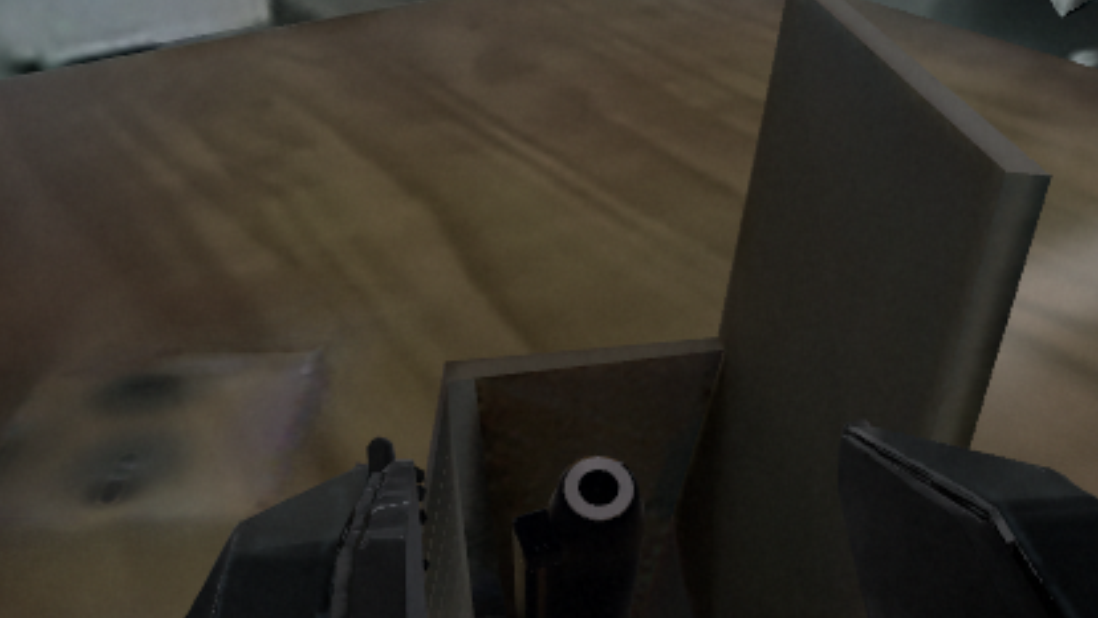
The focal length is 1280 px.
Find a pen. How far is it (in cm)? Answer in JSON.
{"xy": [579, 558], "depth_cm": 13.4}
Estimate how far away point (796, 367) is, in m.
0.181
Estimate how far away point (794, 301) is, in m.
0.183
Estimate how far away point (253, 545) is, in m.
0.077
